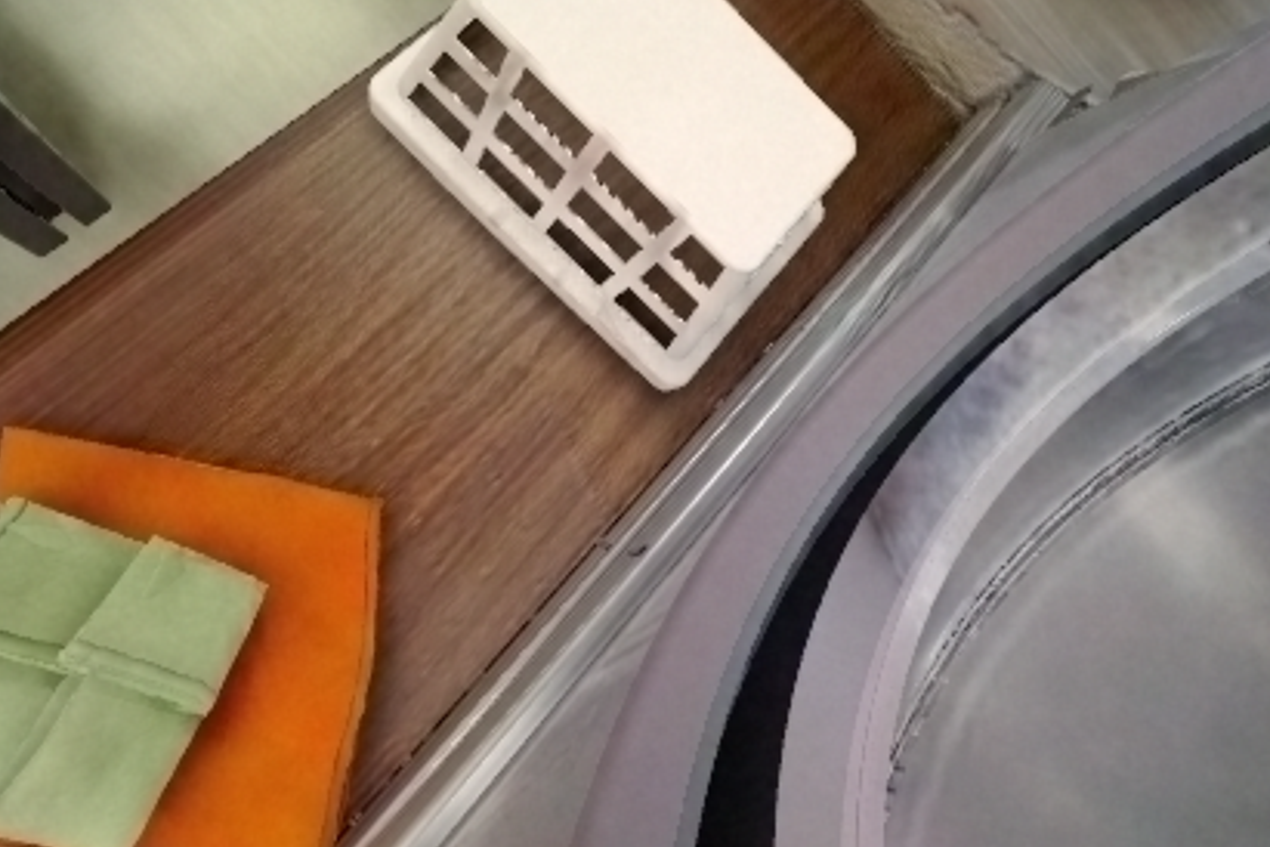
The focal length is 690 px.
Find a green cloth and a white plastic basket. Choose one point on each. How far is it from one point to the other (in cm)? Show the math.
Green cloth: pixel (20, 693), depth: about 17.3 cm
White plastic basket: pixel (752, 180), depth: about 19.4 cm
Gap in the image plane: about 23.1 cm
Depth gap = 19.4 - 17.3 = 2.1 cm
Total distance = sqrt(gap in the image plane^2 + depth gap^2) = sqrt(23.1^2 + 2.1^2) = 23.2 cm
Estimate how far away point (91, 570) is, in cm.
17.6
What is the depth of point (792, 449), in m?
0.138
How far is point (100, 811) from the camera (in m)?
0.161
